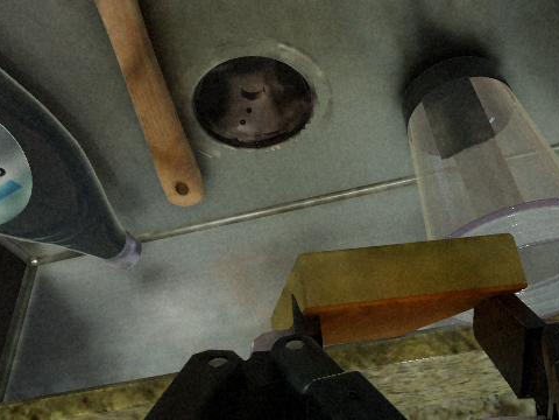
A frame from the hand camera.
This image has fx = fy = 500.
Which of the two, the sponge at pixel (426, 289) or the wooden spoon at pixel (143, 69), is further from the camera?
Answer:
Probably the wooden spoon.
Compute the depth of pixel (294, 223) in camera coordinates. No need to be exact.
Answer:
It's about 43 centimeters away.
Estimate the distance from the camera to pixel (352, 358). No need to be exact.
Answer:
It's 36 centimeters away.
